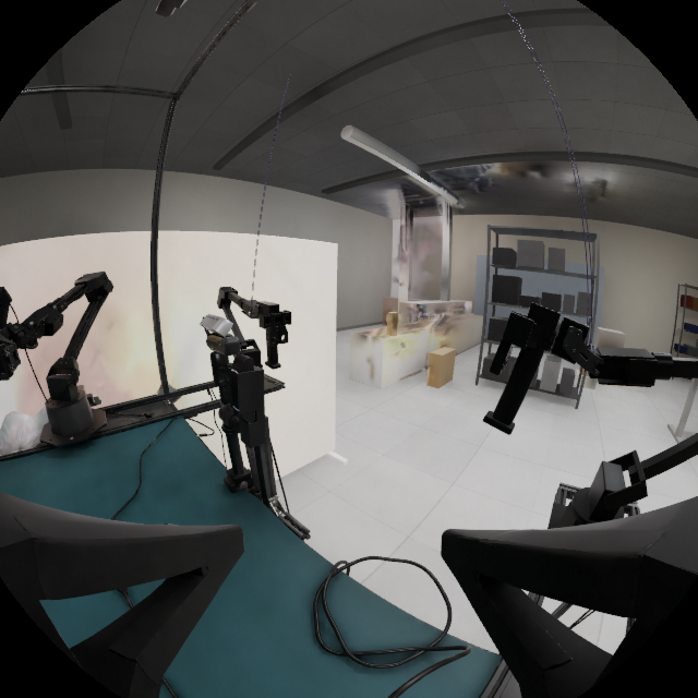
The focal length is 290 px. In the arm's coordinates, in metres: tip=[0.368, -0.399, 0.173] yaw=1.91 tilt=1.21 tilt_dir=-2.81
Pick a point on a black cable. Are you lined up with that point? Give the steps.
Black cable: at (447, 602)
Going straight down, the gripper lands at: (340, 685)
Offset right in the image ≈ 0.131 m
Offset up in the image ≈ 0.103 m
Image right, in the arm's axes = (cos(yaw), sin(yaw)) = (cos(1.91), sin(1.91)) = (-0.333, 0.943)
Image up, in the arm's axes = (-sin(yaw), cos(yaw)) = (-0.943, -0.333)
Move = offset right × image right + offset up × image up = 0.131 × (-0.333, 0.943) + 0.103 × (-0.943, -0.333) = (-0.141, 0.089) m
New position = tip + move = (0.368, -0.399) + (-0.141, 0.089) = (0.227, -0.310) m
Length of the move = √((-0.141)² + 0.089²) = 0.167 m
Lined up (within 0.02 m)? 0.167 ≥ 0.02, so no
